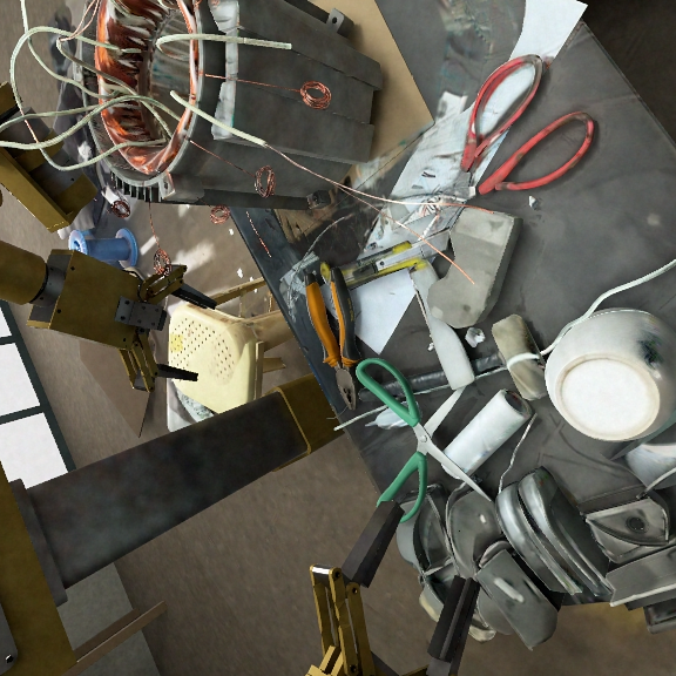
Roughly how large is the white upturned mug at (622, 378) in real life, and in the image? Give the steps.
Actual size ≈ 9.9 cm
Edges: (572, 327), (665, 421)
Size in pixels = √((665 - 572)² + (421 - 327)²) = 132 px
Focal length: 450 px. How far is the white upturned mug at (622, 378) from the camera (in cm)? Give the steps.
Distance from the camera = focal length × actual size / size in pixels = 450 × 9.9 / 132 = 33.8 cm
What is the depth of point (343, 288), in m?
0.56
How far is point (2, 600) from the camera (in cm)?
51.9
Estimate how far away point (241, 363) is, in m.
1.29
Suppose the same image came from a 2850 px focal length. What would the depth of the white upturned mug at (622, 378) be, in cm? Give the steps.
Distance from the camera = focal length × actual size / size in pixels = 2850 × 9.9 / 132 = 213.8 cm
